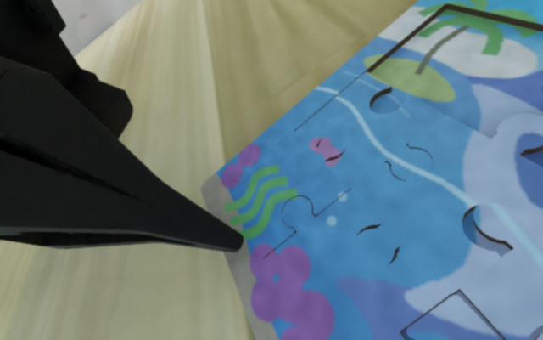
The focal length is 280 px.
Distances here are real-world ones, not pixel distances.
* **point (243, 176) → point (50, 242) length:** 7.7 cm
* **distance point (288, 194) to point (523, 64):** 8.8 cm
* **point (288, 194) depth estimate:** 10.8 cm
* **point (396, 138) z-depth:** 9.7 cm
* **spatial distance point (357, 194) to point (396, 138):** 2.4 cm
